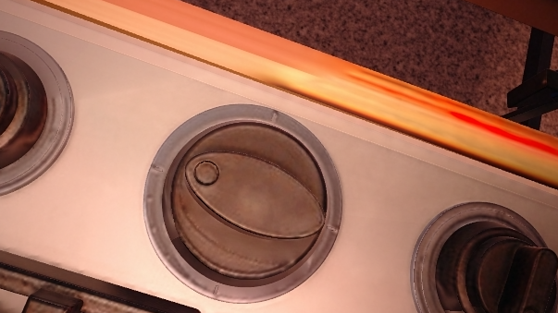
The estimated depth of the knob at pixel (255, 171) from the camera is eleven centimetres.
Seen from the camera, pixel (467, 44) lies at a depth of eighty-one centimetres.
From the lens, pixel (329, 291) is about thirteen centimetres away.
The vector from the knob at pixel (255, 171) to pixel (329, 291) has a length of five centimetres.
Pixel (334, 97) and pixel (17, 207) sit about eleven centimetres from each other.
